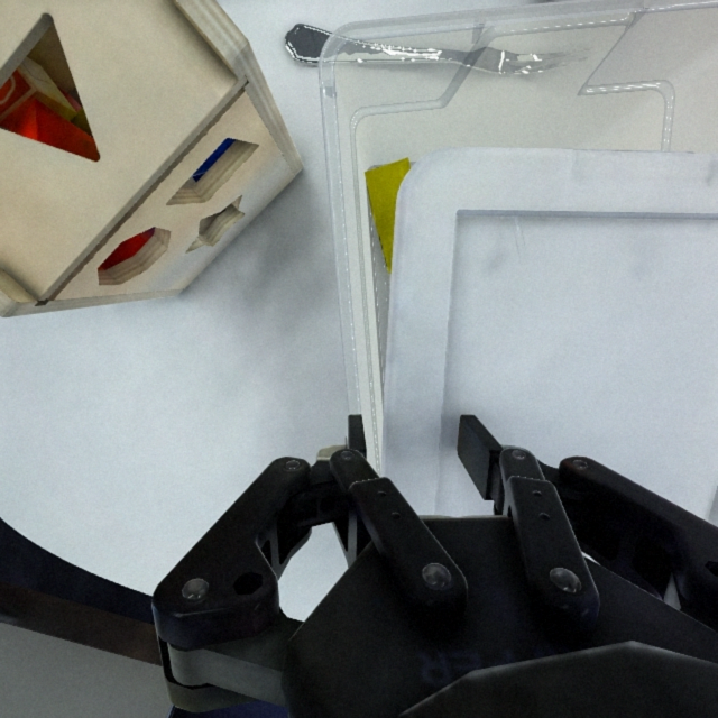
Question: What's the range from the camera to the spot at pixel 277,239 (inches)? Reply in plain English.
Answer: From where the picture was taken, the spot at pixel 277,239 is about 10.5 inches away.

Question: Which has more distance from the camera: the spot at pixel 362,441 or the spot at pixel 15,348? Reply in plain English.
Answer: Of the spot at pixel 15,348 and the spot at pixel 362,441, the one farther from the camera is the spot at pixel 15,348.

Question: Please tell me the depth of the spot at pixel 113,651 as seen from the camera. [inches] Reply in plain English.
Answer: The distance between the lens and the spot at pixel 113,651 is 45.7 inches.

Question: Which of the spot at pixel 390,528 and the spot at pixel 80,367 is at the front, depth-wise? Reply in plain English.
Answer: Looking at the spot at pixel 390,528 and the spot at pixel 80,367, what sits nearer the lens is the spot at pixel 390,528.

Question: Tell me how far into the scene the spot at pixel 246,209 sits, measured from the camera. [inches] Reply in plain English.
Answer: From where the picture was taken, the spot at pixel 246,209 is about 9.3 inches away.

